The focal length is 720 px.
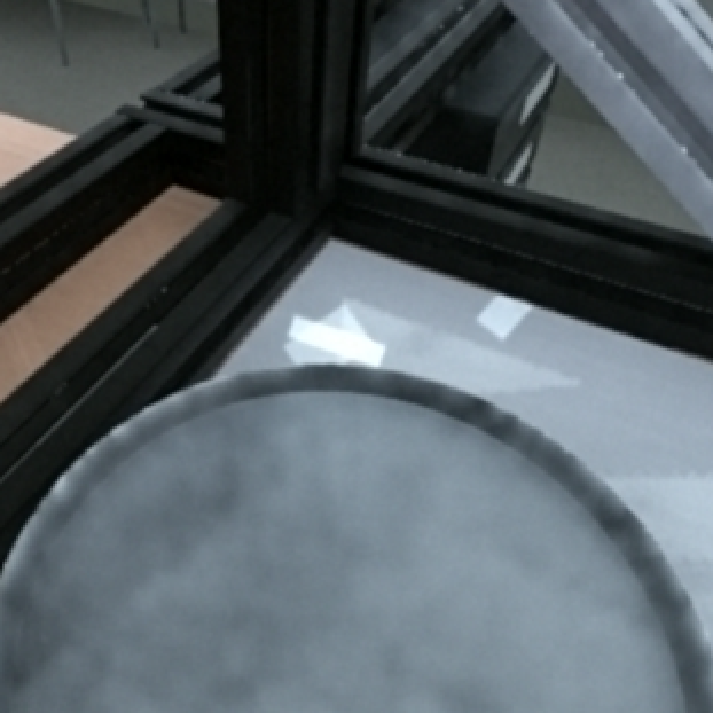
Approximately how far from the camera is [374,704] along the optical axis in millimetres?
83

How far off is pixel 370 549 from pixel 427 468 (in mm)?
16

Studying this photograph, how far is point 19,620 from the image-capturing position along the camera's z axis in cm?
8.4

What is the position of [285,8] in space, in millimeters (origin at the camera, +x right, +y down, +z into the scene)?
(-15, -69, 139)

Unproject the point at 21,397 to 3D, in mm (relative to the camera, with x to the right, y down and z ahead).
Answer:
(-62, 7, 125)

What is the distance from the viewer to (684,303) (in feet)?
0.57

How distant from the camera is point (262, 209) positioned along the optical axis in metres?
0.18

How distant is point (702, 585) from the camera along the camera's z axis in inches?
5.38

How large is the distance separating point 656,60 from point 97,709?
5.68 inches

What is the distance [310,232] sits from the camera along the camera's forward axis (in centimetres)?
19.5

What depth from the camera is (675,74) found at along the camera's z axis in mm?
144

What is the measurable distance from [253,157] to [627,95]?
0.266ft

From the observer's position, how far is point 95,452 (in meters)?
0.10

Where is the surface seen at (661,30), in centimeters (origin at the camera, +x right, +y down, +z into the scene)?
(5.5, -6.0, 14.1)

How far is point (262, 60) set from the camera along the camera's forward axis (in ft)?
0.51

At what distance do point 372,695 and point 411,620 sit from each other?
0.42 inches
